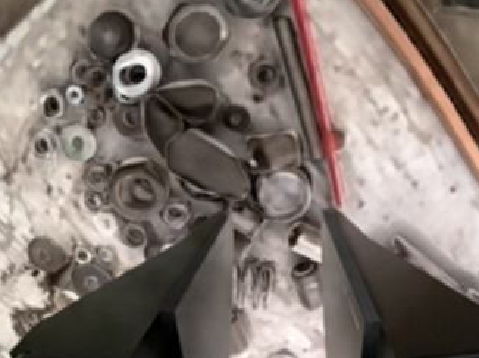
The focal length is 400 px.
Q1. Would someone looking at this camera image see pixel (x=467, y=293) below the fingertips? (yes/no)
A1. yes

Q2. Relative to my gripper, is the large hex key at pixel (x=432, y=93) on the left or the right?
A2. right

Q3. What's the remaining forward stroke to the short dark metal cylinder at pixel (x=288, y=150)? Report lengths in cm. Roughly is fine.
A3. roughly 4 centimeters

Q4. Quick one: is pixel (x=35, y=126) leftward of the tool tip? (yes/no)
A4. yes

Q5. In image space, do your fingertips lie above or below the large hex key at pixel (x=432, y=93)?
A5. below

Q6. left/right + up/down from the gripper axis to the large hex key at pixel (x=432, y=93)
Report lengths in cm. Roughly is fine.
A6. right: 6 centimeters, then up: 5 centimeters

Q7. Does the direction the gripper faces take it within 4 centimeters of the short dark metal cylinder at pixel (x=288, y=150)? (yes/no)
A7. yes

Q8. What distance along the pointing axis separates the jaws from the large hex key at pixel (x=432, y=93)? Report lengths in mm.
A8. roughly 41 millimeters

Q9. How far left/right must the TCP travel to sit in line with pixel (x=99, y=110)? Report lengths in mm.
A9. left: 76 millimeters

